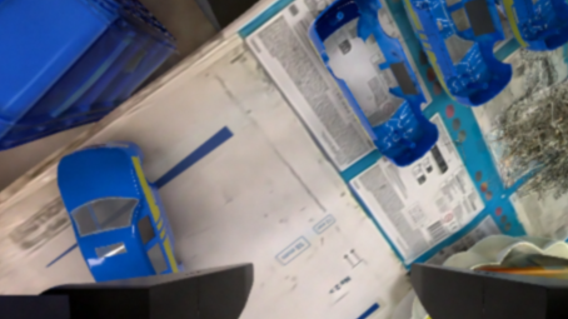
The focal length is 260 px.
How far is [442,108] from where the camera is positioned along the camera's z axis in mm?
230

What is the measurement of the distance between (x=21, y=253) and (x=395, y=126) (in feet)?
0.986

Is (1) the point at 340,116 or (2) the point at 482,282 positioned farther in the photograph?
(1) the point at 340,116

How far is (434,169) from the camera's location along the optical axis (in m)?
0.241

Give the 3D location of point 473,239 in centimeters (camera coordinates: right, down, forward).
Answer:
(22.1, 9.3, 27.7)

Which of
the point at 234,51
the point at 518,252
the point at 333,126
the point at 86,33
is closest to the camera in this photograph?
the point at 234,51

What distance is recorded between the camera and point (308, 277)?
0.853ft

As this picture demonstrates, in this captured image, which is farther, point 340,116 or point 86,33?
point 86,33

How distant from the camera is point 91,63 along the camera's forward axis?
46.9cm

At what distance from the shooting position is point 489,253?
0.229 metres

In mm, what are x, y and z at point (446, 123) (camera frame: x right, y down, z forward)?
(158, -35, 234)

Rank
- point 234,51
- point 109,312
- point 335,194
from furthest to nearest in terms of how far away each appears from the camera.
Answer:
point 335,194 > point 234,51 > point 109,312

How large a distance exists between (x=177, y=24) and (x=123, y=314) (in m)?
0.914

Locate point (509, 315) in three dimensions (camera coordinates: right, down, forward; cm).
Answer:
(6.2, 4.3, 6.4)

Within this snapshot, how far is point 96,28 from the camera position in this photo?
41.2cm

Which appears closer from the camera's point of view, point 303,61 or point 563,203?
point 303,61

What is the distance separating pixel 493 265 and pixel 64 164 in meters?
0.429

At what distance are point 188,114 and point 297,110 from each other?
81 millimetres

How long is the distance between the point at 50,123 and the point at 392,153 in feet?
2.032

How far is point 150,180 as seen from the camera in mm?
217

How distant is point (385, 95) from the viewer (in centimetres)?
21.3

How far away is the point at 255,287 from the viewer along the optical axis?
0.842 feet

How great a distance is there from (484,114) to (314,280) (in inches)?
9.37
